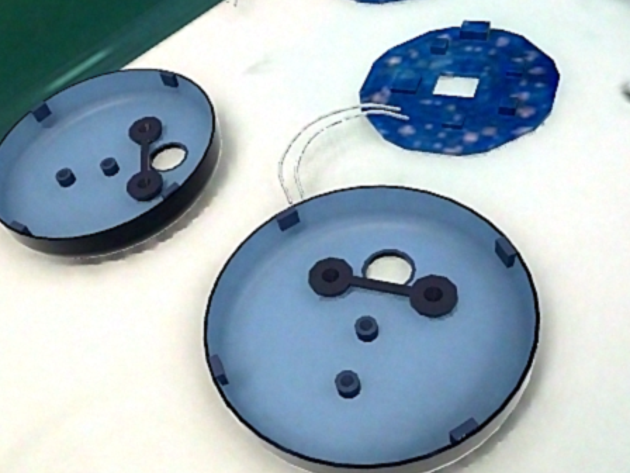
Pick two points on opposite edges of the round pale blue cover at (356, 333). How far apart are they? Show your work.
Actual span ≈ 6.6 cm
Endpoints: (203, 333), (538, 333)
Span in the image = 538 - 203 = 335 px
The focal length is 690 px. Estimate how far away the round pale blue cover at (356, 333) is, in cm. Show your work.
Distance from the camera = focal length * actual span / span in the image = 690 * 6.6 / 335 = 13.6 cm
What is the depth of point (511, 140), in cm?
16.9
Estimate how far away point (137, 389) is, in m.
0.150
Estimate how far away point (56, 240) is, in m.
0.167
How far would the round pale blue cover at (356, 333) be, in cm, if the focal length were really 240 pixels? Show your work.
Distance from the camera = focal length * actual span / span in the image = 240 * 6.6 / 335 = 4.7 cm
